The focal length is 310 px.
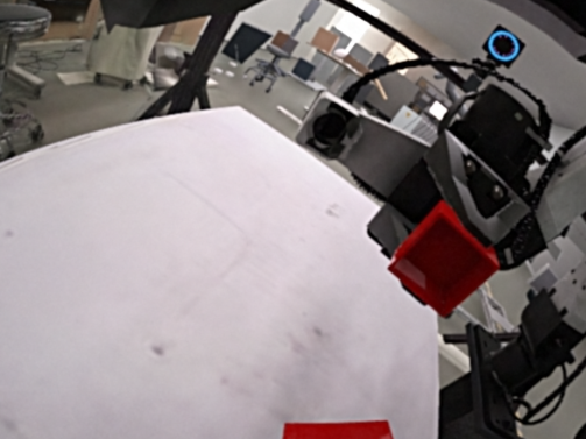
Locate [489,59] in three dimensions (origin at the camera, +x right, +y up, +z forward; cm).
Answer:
(71.5, 62.8, 90.7)

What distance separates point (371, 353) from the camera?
0.281m

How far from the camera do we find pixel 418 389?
0.270m

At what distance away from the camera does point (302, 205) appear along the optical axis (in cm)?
43.6

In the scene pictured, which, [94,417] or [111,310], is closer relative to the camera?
[94,417]

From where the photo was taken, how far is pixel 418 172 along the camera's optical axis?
173mm

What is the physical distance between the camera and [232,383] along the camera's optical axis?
192 mm

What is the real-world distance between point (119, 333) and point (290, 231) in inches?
9.24

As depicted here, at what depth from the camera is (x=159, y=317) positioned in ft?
0.664

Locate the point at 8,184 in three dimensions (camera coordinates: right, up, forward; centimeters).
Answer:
(-25.8, 4.0, 20.0)

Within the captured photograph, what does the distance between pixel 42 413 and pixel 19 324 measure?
0.060 meters

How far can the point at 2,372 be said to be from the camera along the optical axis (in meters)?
0.110

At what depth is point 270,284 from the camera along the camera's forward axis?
0.287 m

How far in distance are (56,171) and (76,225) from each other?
0.077 metres

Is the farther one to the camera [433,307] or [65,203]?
[65,203]

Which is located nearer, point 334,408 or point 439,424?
point 334,408

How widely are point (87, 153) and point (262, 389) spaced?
0.294 m

